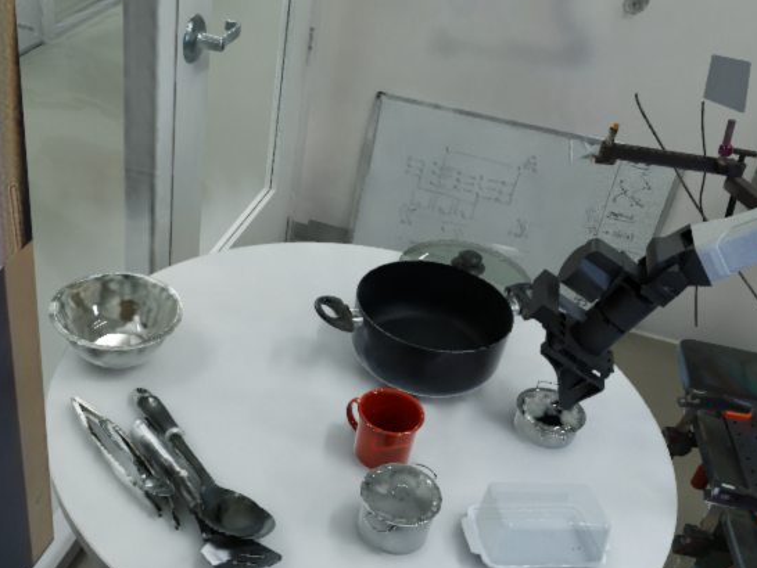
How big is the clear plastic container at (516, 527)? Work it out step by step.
Physical size ≈ 15.9 cm
Opposite edges: (475, 524), (611, 524)
Size in the image = 611 − 475 = 136 px
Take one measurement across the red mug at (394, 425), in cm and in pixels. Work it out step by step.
Physical size ≈ 9.5 cm
Opposite edges: (355, 432), (424, 421)
Size in the image = √((424 − 355)² + (432 − 421)²) = 70 px
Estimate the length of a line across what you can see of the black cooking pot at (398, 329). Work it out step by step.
Physical size ≈ 28.8 cm
Opposite edges: (314, 303), (505, 346)
Size in the image = √((505 − 314)² + (346 − 303)²) = 196 px
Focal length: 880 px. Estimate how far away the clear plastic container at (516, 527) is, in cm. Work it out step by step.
Distance = focal length × physical size / size in the image = 880 × 15.9 / 136 = 102.9 cm
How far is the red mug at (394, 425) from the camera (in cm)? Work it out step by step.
Distance = focal length × physical size / size in the image = 880 × 9.5 / 70 = 119.4 cm
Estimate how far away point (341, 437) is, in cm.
126.0
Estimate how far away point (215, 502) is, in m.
1.133
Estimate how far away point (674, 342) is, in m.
2.765
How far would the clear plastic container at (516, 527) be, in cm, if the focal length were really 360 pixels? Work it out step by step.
Distance = focal length × physical size / size in the image = 360 × 15.9 / 136 = 42.1 cm
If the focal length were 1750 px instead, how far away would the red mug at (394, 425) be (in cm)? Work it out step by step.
Distance = focal length × physical size / size in the image = 1750 × 9.5 / 70 = 237.5 cm
